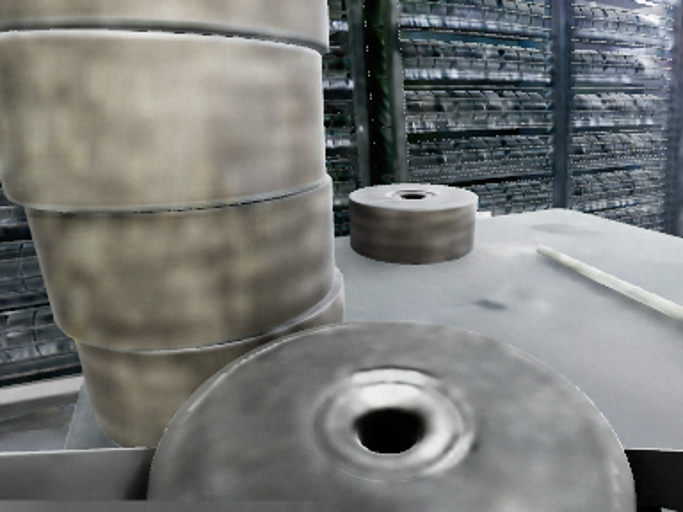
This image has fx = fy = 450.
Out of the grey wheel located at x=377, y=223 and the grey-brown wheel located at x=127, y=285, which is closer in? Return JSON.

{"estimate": "grey-brown wheel"}

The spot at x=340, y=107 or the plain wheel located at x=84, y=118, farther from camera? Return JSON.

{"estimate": "spot at x=340, y=107"}

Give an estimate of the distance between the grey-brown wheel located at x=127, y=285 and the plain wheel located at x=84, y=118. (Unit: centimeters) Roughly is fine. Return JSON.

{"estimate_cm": 4}

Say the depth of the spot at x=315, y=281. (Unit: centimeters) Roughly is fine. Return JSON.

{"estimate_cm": 15}

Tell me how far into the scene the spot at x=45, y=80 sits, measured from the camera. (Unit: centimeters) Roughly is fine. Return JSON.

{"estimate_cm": 10}

